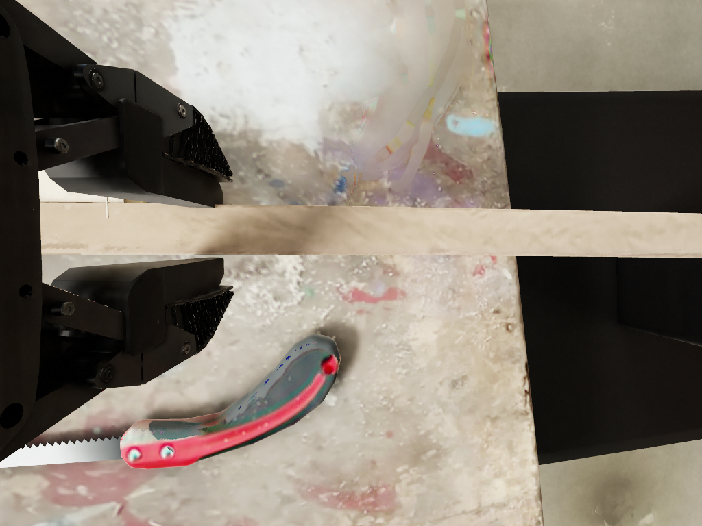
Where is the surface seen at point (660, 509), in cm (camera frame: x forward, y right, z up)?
(87.0, 73.1, -58.4)

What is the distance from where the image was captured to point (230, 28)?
9.50 inches

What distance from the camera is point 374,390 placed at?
0.881 ft

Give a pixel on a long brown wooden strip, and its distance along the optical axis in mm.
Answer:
[350,233], 190 mm

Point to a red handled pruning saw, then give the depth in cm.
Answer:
(272,414), 23.9 cm

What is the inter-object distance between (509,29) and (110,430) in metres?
0.966

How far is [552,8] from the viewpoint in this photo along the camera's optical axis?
2.641ft

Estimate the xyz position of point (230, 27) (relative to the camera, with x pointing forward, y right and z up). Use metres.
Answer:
(0.241, -0.079, 0.155)

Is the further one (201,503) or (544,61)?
(544,61)

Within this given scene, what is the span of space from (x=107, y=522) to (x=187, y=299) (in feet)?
0.701

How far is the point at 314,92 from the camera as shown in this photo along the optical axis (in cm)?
25.1

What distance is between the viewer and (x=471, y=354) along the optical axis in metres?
0.278

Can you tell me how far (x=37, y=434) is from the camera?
0.296ft

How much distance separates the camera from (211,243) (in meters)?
0.182

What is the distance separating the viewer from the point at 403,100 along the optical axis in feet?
0.853

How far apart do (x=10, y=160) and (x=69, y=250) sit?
0.134 m

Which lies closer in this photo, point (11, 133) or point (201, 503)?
point (11, 133)

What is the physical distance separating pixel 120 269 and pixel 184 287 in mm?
29

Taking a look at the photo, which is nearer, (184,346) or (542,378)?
(184,346)
